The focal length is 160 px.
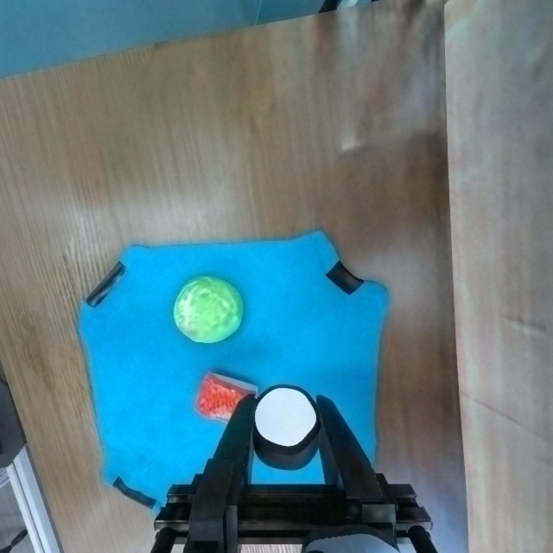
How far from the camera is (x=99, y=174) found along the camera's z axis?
0.15 metres

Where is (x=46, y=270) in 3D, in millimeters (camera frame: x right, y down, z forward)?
(-229, -6, 159)

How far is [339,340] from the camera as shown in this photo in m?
0.16

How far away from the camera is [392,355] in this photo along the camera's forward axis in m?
0.16

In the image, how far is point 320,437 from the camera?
90 millimetres

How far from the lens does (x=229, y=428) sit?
0.08 metres

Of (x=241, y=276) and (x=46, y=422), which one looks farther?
(x=46, y=422)

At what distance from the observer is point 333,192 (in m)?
0.15

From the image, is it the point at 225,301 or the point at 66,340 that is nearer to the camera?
the point at 225,301

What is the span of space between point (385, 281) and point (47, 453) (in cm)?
41.1

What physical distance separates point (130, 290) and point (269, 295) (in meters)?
0.14

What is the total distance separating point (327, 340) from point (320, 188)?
144 mm

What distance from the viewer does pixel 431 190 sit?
0.14 metres

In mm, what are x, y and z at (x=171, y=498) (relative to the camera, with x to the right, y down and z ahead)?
(-43, 91, 65)

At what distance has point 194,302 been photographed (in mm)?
129

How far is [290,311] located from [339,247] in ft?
0.25
